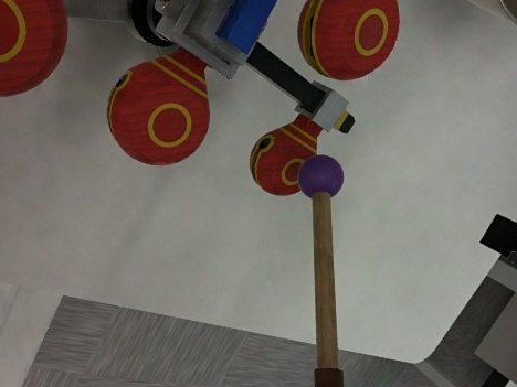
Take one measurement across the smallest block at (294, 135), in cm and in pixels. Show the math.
Physical size ≈ 6.1 cm
Edge pixels: (264, 190), (323, 85)
Size in pixels = √((323 − 264)² + (190 − 85)²) = 120 px
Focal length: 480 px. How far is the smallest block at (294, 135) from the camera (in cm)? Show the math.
Distance from the camera = focal length × physical size ÷ size in pixels = 480 × 6.1 ÷ 120 = 24.4 cm
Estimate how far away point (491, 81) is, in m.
0.48
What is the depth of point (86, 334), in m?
1.31
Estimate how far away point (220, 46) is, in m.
0.19
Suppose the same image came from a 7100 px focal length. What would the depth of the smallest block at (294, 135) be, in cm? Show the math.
Distance from the camera = focal length × physical size ÷ size in pixels = 7100 × 6.1 ÷ 120 = 360.9 cm
